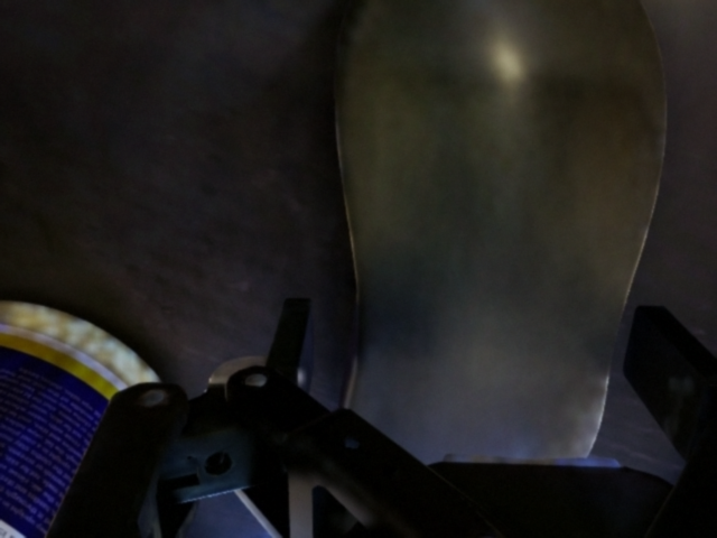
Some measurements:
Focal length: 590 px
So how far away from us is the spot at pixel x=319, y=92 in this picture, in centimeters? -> 16.1
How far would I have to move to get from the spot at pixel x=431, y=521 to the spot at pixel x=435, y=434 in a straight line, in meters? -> 0.072
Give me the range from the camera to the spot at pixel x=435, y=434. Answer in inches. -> 5.9
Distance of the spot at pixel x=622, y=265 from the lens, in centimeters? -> 13.5
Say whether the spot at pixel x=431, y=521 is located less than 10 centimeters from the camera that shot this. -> Yep.
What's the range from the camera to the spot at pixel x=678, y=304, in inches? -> 7.3
